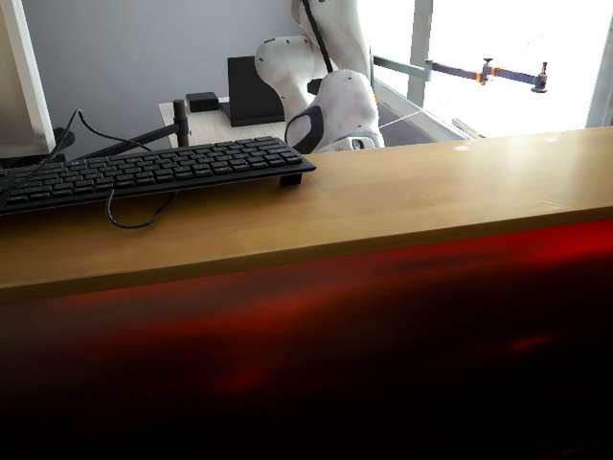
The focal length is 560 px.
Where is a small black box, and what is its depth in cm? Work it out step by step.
Position in the image: (205, 98)
Endpoints: (186, 103), (219, 100)
Apparent size = sqrt((219 - 186)**2 + (103 - 100)**2) = 33 px
Physical size ~ 12.9 cm
Distance from the camera = focal length * physical size / apparent size = 560 * 12.9 / 33 = 218.9 cm
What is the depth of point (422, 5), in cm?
194.0
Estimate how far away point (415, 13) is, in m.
2.01
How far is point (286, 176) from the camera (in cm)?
58.5
